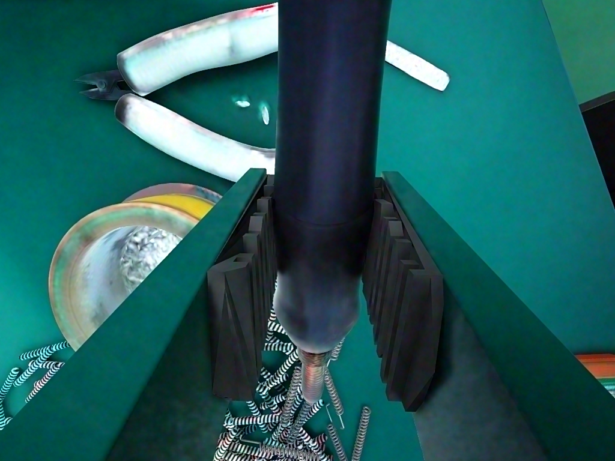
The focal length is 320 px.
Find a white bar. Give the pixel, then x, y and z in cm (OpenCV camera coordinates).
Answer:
(431, 76), at (6.5, -8.0, 16.7)

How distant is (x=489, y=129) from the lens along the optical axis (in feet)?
0.57

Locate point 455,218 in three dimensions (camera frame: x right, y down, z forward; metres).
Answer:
(0.085, -0.007, 0.185)

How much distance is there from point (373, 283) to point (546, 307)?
188mm

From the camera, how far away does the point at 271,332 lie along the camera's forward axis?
0.20m

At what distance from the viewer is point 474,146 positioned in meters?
0.18

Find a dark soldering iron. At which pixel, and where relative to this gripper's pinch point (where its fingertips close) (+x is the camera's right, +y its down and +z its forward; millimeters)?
(322,250), offset (-1, 7, -20)

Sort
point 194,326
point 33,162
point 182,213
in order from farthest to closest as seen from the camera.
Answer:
point 33,162 → point 182,213 → point 194,326

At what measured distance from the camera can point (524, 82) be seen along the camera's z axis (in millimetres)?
168

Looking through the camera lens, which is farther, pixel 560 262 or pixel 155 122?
pixel 560 262

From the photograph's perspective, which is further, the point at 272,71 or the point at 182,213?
the point at 272,71

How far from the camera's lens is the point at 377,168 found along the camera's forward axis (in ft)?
0.59

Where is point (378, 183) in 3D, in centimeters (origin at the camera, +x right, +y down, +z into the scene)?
(1.6, -1.0, 7.1)

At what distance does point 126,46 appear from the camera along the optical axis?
0.570ft

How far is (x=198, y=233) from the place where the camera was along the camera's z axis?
4.6cm

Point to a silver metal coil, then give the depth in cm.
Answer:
(304, 408), 19.9 cm

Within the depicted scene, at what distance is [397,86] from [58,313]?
0.21 metres

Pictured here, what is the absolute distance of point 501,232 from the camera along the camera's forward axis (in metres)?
0.18

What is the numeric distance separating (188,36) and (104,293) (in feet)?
0.47

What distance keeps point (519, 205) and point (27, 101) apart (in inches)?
11.25

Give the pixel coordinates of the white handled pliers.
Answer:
[160,61]
